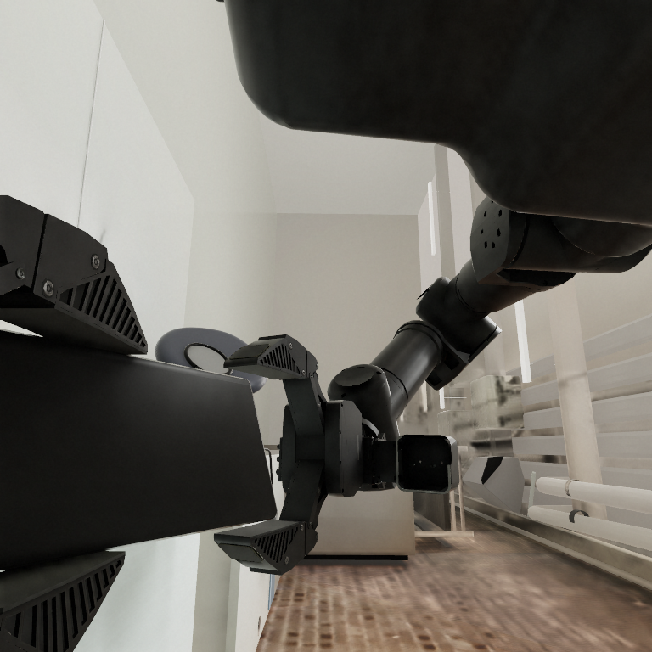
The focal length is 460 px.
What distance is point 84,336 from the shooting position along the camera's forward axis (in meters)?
0.166

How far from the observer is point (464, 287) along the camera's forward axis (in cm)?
63.7

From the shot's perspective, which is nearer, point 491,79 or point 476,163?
point 491,79

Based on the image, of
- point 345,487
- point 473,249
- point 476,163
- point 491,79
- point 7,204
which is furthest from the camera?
point 473,249

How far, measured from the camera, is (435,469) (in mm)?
411

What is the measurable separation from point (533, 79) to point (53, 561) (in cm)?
27.8

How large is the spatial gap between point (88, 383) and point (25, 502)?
4.3 centimetres

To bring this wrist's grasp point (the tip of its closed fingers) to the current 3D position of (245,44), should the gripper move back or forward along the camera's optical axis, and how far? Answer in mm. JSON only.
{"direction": "forward", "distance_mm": 34}

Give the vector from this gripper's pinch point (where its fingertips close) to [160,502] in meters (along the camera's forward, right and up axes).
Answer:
(0.001, 0.018, -0.024)

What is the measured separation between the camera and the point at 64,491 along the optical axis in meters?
0.157

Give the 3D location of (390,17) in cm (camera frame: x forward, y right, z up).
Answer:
(19.7, 2.8, 13.2)

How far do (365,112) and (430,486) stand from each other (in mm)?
312

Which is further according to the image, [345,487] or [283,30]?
[345,487]

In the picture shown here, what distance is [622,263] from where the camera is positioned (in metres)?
0.429

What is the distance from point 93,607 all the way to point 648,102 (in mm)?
297

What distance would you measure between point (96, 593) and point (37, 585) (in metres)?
0.030

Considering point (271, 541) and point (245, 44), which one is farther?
point (271, 541)

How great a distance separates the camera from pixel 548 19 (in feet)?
0.617

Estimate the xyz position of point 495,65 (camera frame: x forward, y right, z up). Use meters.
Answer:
(0.214, 0.079, 0.121)

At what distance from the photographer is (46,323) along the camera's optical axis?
0.149 m

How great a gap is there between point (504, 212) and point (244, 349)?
265mm

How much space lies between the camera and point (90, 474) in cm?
16.7

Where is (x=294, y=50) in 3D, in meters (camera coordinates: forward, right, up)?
(0.217, -0.015, 0.130)

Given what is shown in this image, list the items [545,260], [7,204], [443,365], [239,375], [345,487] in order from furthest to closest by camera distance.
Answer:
[239,375] > [443,365] > [545,260] > [345,487] > [7,204]

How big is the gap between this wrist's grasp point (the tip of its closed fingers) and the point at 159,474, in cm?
2.2

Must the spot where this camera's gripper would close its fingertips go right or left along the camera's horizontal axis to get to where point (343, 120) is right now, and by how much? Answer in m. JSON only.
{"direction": "right", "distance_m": 0.099}

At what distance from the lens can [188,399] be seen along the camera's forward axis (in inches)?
8.63
